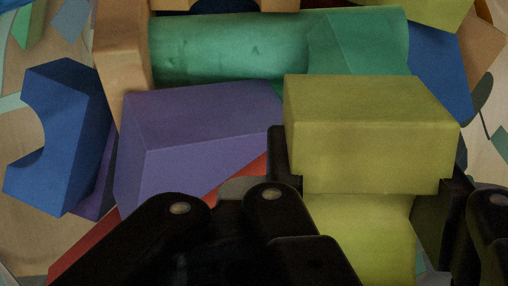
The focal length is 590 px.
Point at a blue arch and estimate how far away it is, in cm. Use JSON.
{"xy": [68, 106], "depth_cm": 29.6}
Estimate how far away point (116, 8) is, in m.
0.271
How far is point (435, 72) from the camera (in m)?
0.357
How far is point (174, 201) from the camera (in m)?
0.115
